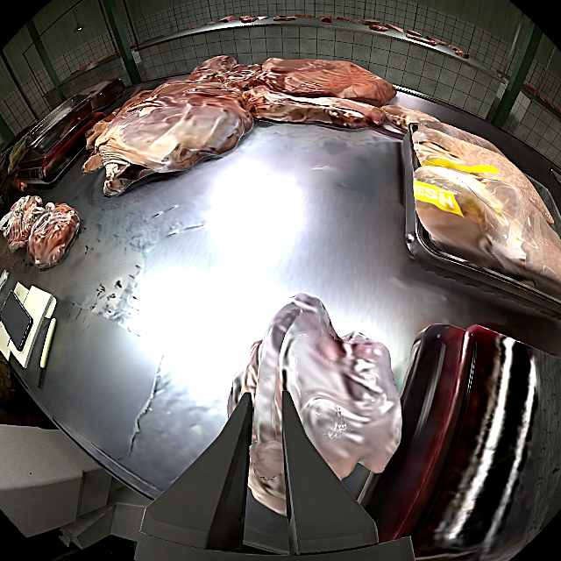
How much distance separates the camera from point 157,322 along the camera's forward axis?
1.040ft

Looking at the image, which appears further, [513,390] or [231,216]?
[231,216]

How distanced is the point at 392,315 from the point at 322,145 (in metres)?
0.371

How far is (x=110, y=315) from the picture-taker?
0.324 m

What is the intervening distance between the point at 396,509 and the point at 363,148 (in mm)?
595

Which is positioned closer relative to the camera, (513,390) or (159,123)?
(513,390)

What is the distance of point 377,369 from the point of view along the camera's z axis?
0.150 metres

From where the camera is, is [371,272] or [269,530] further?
[371,272]

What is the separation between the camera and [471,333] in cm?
19.9

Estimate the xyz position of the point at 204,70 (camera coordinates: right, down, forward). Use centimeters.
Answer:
(-25.0, -69.1, 58.8)

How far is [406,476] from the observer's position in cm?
16.2

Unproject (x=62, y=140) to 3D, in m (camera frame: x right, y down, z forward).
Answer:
(-0.663, -0.426, 0.465)

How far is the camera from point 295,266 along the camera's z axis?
34.4 cm

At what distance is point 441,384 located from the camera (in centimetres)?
19.8

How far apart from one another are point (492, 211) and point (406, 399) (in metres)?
0.247

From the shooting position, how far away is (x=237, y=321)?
314 mm

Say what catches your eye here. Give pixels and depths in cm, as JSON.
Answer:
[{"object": "pork shank", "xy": [358, 113], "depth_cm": 47.0}, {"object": "large raw meat cut", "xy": [152, 127], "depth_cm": 36.0}]

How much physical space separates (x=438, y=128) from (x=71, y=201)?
867 millimetres
